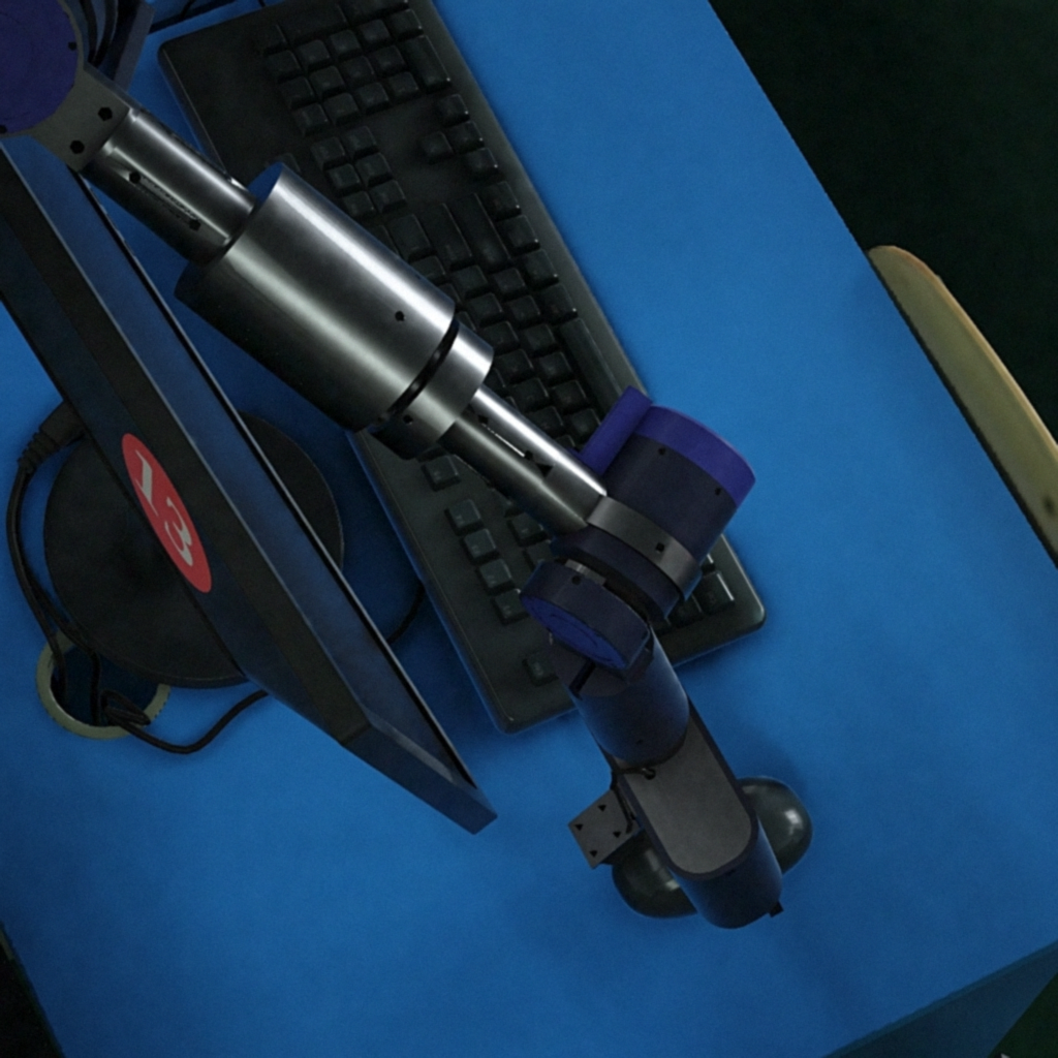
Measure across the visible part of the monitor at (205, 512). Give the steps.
Real span ≈ 15.8 cm
Edges: (70, 621), (293, 442)
Apparent span = √((293 − 70)² + (621 − 442)²) = 286 px
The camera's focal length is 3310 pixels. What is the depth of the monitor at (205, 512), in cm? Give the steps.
Depth = focal length × real span / apparent span = 3310 × 15.8 / 286 = 182.9 cm
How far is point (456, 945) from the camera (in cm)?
170.9
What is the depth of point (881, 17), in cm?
287.1
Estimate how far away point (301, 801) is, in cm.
173.3
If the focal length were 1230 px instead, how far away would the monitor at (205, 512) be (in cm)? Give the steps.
Depth = focal length × real span / apparent span = 1230 × 15.8 / 286 = 68.0 cm
